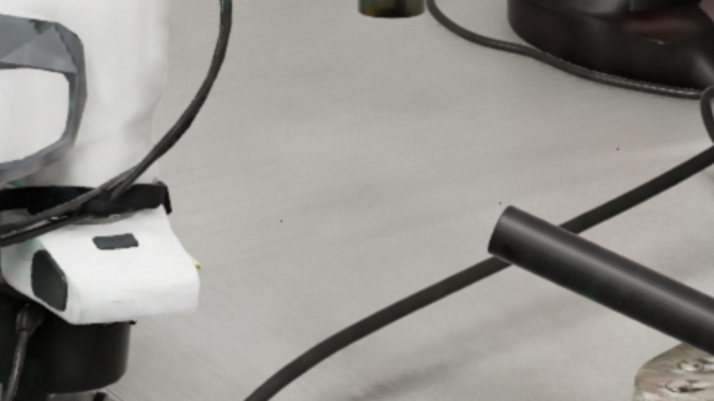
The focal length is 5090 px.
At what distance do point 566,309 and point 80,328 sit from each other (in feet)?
1.205

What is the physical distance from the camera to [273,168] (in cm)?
273.2

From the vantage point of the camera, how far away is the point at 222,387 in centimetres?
250.0

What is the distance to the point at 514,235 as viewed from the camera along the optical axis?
2.071 metres

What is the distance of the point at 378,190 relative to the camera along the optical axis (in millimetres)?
2713

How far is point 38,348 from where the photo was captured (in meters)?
2.311

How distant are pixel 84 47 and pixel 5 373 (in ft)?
0.543

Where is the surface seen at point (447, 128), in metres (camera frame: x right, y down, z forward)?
(0.050, -0.039, 2.789)

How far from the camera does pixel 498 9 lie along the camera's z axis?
9.650 ft

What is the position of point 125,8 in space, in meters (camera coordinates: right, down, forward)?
(-0.103, -0.086, 2.261)

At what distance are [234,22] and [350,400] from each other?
0.463m

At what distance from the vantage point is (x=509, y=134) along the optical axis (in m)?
2.786

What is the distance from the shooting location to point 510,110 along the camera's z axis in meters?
2.814

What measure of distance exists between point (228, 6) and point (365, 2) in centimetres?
7.0

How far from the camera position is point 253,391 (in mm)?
2424

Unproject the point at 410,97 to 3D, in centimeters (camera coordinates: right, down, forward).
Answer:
(3.0, -5.7, 282.3)

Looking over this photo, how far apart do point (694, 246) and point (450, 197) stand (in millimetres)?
136
